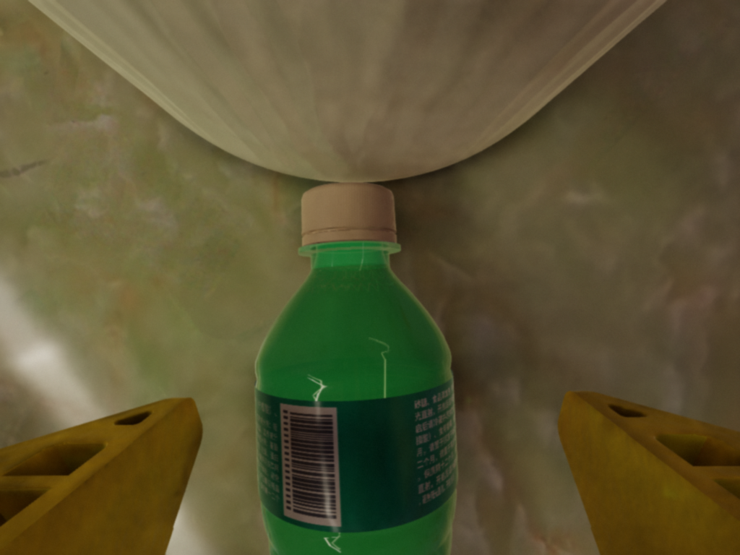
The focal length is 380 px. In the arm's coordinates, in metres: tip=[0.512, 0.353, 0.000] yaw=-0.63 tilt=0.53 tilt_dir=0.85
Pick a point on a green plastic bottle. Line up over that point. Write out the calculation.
Green plastic bottle: at (342, 345)
Where the gripper would land: (371, 369)
Error right in the picture ~ -0.009 m
Error up in the picture ~ 0.018 m
Picture right, in the arm's axes = (cos(yaw), sin(yaw)) = (cos(-0.63), sin(-0.63)) = (0.808, -0.589)
Picture up, in the arm's axes = (-sin(yaw), cos(yaw)) = (0.589, 0.808)
Move = error right * picture right + error up * picture up = -0.009 * (0.808, -0.589) + 0.018 * (0.589, 0.808) = (0.003, 0.020) m
Target = tip + move = (0.512, 0.353) + (0.003, 0.020) = (0.515, 0.373) m
Length of the move = sqrt(0.003**2 + 0.020**2) = 0.02022 m
Lined up to begin with (within 0.02 m)? 0.02022 >= 0.02, so no
